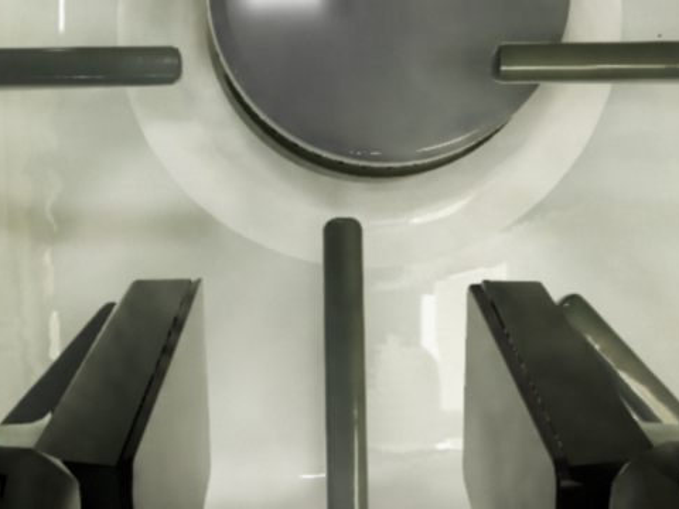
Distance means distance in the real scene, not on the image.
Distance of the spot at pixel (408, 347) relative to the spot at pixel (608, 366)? 5.8 centimetres.
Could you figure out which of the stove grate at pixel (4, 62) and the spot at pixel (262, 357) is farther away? The spot at pixel (262, 357).
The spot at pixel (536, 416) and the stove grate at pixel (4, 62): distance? 11.6 centimetres.
